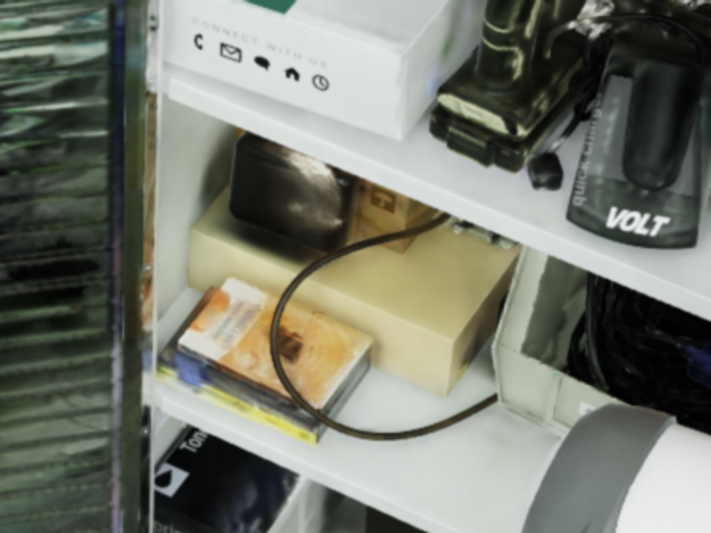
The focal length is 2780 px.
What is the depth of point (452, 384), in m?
2.121
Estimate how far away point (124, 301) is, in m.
1.974
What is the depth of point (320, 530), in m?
2.340
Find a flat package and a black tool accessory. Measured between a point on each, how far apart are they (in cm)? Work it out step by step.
Flat package: at (196, 381), depth ~ 210.2 cm
Black tool accessory: at (652, 167), depth ~ 179.2 cm
Difference across the image ~ 32.5 cm
Depth difference = 210.2 - 179.2 = 31.0 cm
Total distance = sqrt(difference across the image**2 + depth difference**2) = sqrt(32.5**2 + 31.0**2) = 44.9 cm
